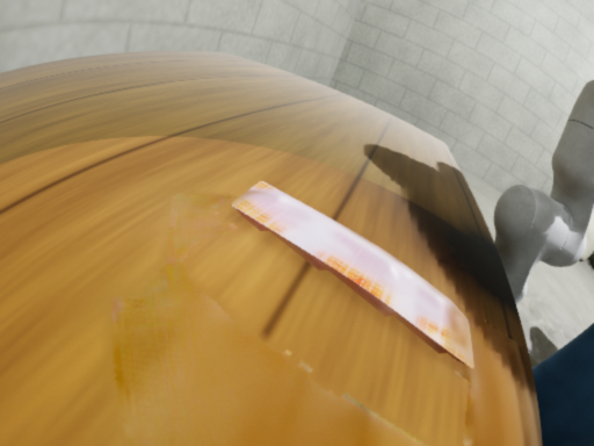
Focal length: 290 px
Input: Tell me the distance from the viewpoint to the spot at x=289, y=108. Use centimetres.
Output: The depth is 37.4 cm.
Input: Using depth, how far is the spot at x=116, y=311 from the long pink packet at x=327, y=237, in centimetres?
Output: They're about 10.4 cm apart.
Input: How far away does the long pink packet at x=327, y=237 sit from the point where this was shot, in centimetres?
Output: Looks like 14.6 cm.
